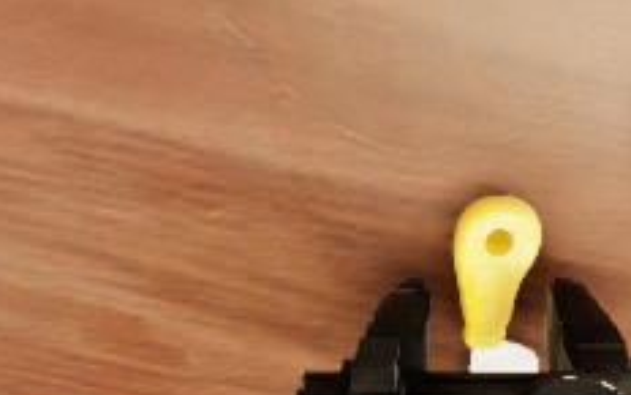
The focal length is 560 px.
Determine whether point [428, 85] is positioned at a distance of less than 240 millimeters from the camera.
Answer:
Yes.
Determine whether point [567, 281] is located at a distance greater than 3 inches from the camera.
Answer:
Yes.
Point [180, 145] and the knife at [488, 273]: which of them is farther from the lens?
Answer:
The more distant is point [180, 145].
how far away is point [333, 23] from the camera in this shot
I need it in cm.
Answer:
Its depth is about 16.6 centimeters.
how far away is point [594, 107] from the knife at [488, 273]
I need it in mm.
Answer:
Approximately 58 millimeters.
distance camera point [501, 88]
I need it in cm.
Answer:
Close to 16.0 centimeters.
